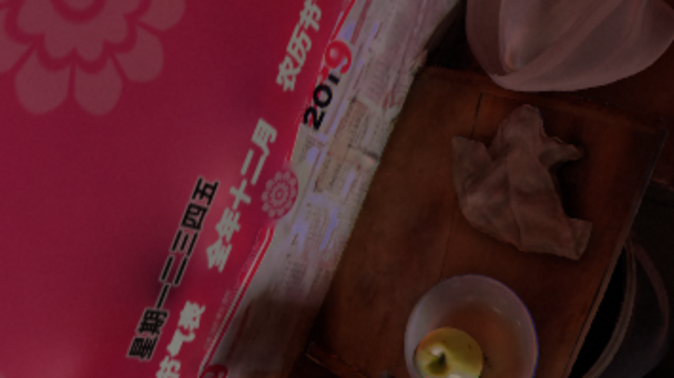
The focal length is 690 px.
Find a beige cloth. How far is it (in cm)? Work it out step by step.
Pixel: (517, 166)
Edges: (508, 114), (530, 252)
Size in pixels = sqrt((530 - 508)^2 + (252 - 114)^2) = 140 px
Physical size: about 20.0 cm
Depth = focal length * physical size / size in pixels = 690 * 20.0 / 140 = 98.6 cm
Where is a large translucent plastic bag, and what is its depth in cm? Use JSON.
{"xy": [561, 19], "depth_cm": 83.7}
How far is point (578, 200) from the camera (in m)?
0.93
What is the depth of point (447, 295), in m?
1.00
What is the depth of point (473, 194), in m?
0.97
